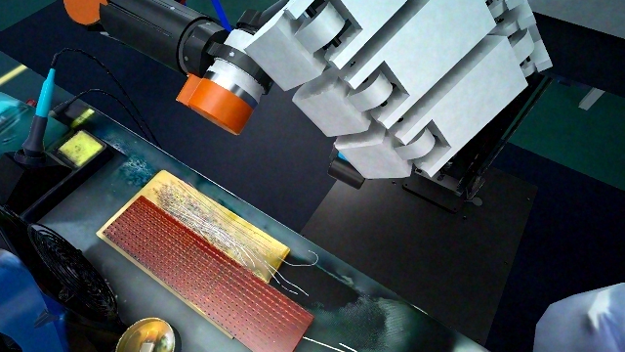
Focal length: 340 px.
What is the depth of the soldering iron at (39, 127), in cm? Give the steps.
Actual span ≈ 11.2 cm
Edge pixels: (30, 156), (54, 85)
Apparent span = √((54 - 30)² + (156 - 85)²) = 75 px
Distance = focal length × actual span / apparent span = 340 × 11.2 / 75 = 50.8 cm
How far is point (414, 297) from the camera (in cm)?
85.4
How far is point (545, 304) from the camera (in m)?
1.187
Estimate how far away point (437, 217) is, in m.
0.970
